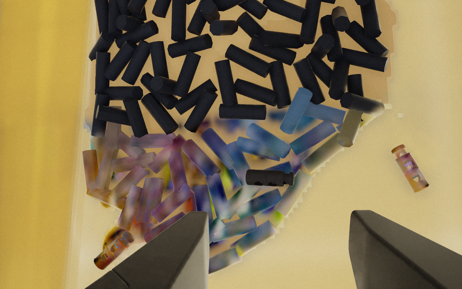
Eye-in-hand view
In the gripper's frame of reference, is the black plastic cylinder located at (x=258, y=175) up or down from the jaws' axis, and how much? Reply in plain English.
The up/down move of the end effector in its own frame that lines it up with the black plastic cylinder located at (x=258, y=175) is 0.040 metres down.
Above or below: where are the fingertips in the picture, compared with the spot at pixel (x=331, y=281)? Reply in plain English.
The fingertips appear above the spot at pixel (x=331, y=281) in the picture.
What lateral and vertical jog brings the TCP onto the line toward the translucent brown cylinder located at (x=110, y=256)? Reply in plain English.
The offset is 0.075 metres to the left and 0.086 metres down.
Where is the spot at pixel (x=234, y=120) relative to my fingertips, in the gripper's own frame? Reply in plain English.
Measured from the fingertips in the end effector's frame, the spot at pixel (x=234, y=120) lies 0.010 metres to the left, 0.020 metres down and 0.157 metres forward.
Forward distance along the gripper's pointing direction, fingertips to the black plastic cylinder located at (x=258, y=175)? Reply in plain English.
About 0.130 metres.
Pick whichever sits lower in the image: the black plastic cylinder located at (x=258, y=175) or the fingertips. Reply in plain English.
In the image, the fingertips appear lower than the black plastic cylinder located at (x=258, y=175).
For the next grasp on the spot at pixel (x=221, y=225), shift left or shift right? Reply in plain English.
My answer: left.
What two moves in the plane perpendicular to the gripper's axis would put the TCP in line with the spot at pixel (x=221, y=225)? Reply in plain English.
In the gripper frame, pointing the fingers straight at the spot at pixel (x=221, y=225) calls for a shift of 0.017 metres to the left and 0.066 metres down.
